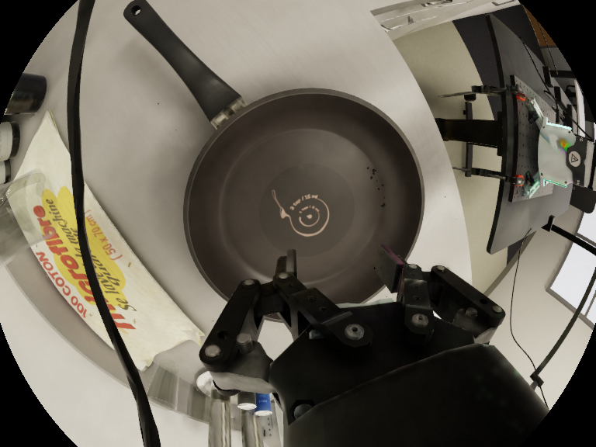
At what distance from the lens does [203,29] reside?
18.4 cm

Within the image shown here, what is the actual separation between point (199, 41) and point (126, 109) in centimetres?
13.5

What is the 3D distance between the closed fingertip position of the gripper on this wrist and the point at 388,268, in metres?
0.045

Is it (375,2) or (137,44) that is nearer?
(137,44)

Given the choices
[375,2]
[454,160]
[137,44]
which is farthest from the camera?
[454,160]

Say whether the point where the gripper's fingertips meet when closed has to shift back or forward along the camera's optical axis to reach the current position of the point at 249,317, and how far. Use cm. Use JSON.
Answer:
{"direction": "back", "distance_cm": 7.7}

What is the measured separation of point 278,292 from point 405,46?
1.686 metres

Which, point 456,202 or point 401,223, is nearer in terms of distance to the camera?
point 401,223

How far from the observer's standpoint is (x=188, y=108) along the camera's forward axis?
8.83 inches

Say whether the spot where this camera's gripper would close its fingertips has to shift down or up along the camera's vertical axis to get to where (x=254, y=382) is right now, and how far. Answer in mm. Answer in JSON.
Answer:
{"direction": "down", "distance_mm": 31}

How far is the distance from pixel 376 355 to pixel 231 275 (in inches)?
10.28

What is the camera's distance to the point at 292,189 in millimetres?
284

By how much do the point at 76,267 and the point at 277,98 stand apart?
1.504 ft

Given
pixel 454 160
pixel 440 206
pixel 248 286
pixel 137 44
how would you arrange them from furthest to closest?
pixel 454 160, pixel 440 206, pixel 137 44, pixel 248 286

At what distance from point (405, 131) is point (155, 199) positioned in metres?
0.381

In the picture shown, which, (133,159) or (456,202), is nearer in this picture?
(133,159)

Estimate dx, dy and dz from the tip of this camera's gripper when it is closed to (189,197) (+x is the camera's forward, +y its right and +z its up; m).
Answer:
(0.043, -0.145, 0.054)

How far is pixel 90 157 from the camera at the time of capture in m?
0.209

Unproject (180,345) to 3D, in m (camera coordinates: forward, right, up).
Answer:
(0.360, -0.249, -0.259)

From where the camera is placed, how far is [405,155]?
0.248 metres

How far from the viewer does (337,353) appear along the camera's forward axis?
65 millimetres

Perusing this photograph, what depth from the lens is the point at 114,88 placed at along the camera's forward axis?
18.4 cm

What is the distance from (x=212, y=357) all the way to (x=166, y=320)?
1.184ft

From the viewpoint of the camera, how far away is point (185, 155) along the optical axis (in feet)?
0.806

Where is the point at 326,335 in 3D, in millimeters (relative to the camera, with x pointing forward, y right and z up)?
(70, 10, -40)

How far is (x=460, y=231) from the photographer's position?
382 millimetres

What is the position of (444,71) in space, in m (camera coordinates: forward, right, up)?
(1.079, 1.106, 1.152)
